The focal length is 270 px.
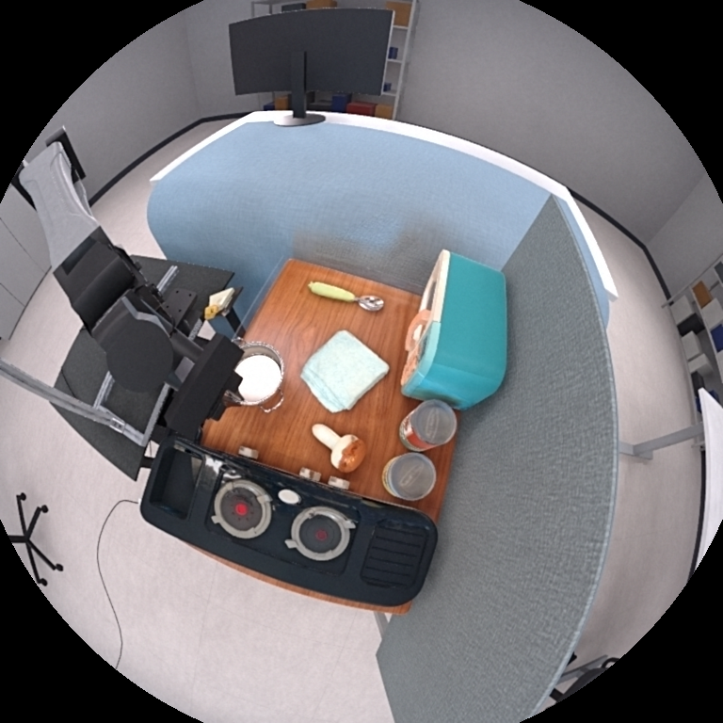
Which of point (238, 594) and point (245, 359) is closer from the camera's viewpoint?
point (245, 359)

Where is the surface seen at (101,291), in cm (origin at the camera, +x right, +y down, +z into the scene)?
(-23.4, -6.3, 15.8)

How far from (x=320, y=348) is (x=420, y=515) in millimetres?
310

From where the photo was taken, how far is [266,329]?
18.62 inches

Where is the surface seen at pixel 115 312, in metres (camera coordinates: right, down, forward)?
(-0.176, -0.035, 0.136)

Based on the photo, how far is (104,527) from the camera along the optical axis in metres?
0.72

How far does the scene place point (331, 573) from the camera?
28.7 centimetres

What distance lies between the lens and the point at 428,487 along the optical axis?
1.115 feet

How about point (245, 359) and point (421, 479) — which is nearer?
point (421, 479)

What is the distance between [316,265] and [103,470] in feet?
4.76

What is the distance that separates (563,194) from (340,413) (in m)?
1.14

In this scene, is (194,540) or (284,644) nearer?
(194,540)

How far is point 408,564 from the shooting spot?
300 mm

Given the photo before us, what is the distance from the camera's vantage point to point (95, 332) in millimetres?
127

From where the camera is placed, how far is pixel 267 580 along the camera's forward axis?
302mm

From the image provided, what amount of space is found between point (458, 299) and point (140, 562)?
5.154 ft

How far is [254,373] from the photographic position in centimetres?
40.2
